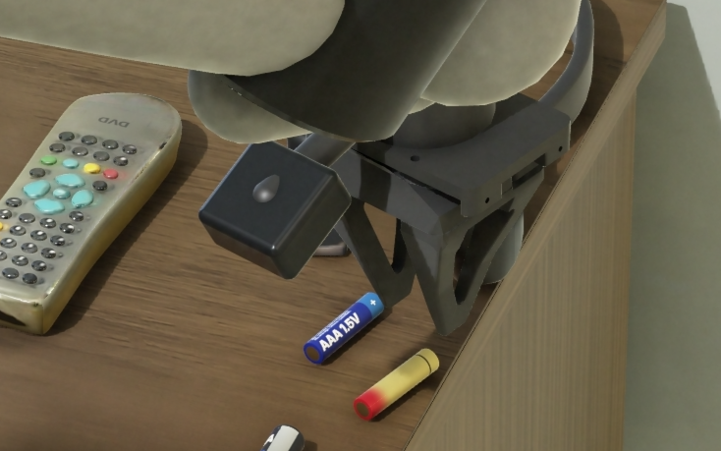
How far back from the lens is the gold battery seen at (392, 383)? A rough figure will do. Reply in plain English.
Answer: The depth of the gold battery seen at (392, 383) is 5 feet.
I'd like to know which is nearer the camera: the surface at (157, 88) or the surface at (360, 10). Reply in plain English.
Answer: Between the surface at (157, 88) and the surface at (360, 10), the one more in the foreground is the surface at (360, 10).
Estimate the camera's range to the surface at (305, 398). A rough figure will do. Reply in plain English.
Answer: The range from the camera to the surface at (305, 398) is 5 feet.
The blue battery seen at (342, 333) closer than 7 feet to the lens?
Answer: Yes.
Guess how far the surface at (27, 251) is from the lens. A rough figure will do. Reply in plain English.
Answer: The surface at (27, 251) sits 5 feet from the camera.
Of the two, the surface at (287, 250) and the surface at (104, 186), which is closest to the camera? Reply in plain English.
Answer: The nearer to the camera, of the surface at (287, 250) and the surface at (104, 186), is the surface at (287, 250).
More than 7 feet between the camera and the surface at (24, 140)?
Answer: No.
